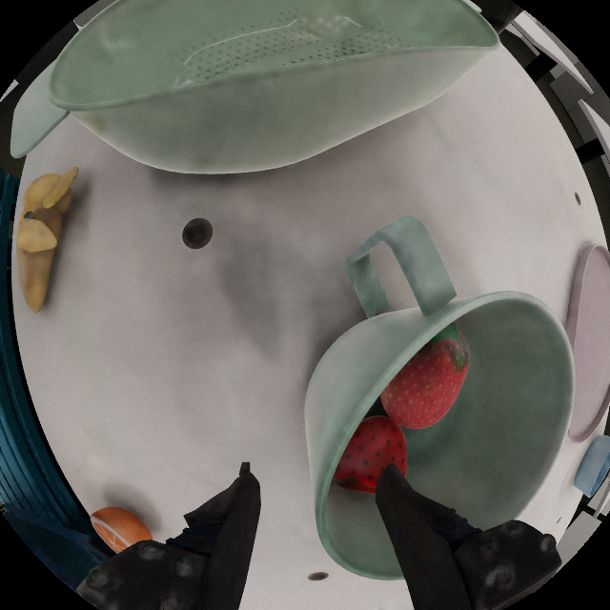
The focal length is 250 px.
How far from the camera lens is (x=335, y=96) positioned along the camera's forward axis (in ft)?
0.200

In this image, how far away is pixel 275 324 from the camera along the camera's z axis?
13.8 cm

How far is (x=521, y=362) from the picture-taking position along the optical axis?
9.3cm

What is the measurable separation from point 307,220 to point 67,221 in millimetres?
183

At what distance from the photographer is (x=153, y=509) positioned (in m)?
0.126

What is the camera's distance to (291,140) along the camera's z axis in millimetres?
82

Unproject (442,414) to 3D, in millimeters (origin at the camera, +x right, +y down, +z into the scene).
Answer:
(67, 53, 104)

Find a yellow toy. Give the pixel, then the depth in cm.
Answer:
[34, 284], 10.3 cm

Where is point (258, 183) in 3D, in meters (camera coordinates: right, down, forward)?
(-0.028, -0.073, 0.138)

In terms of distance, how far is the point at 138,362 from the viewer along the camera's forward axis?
129 millimetres

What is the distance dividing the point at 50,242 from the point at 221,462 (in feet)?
0.569

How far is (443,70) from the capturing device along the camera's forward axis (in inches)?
2.57

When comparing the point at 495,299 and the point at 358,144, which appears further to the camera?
the point at 358,144

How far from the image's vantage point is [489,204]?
0.504 ft

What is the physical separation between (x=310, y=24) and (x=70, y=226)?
264mm

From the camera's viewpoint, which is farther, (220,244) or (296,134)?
(220,244)

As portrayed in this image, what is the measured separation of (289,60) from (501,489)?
324 millimetres

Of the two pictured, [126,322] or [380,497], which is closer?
[380,497]
